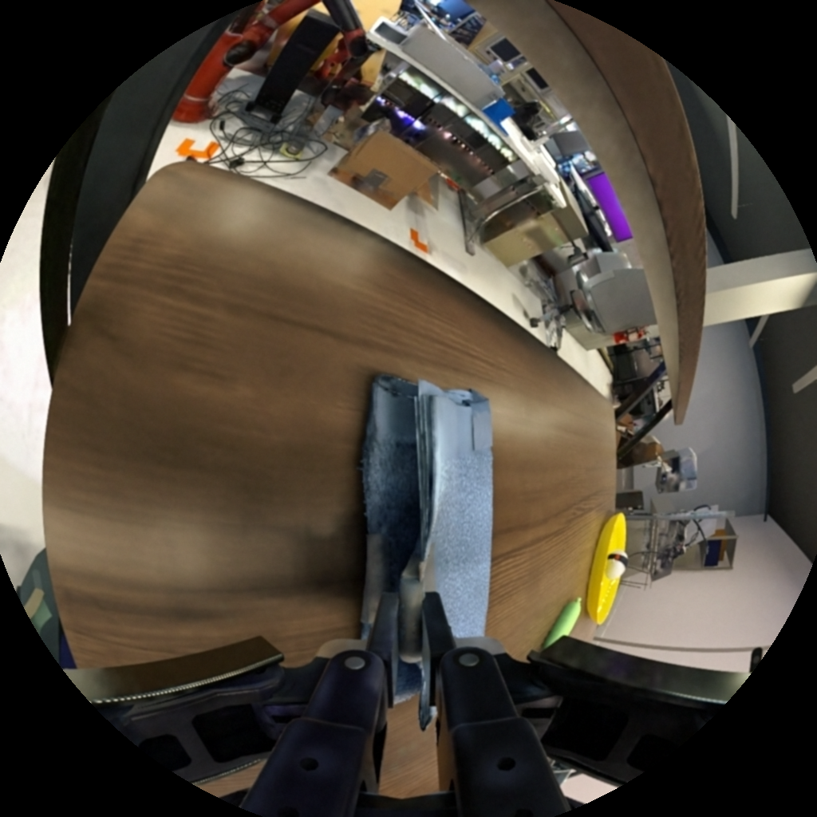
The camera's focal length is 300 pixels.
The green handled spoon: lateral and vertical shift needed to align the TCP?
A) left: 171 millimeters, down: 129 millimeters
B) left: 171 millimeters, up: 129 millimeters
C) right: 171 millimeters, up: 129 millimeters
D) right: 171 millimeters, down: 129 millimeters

D

